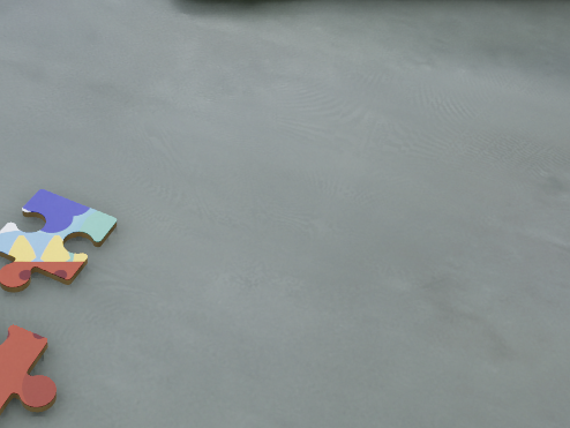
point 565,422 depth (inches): 9.4
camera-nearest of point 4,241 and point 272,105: point 4,241
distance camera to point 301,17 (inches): 14.8
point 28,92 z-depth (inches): 12.2
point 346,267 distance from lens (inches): 10.5
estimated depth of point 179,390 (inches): 8.9
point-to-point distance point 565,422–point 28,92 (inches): 8.4
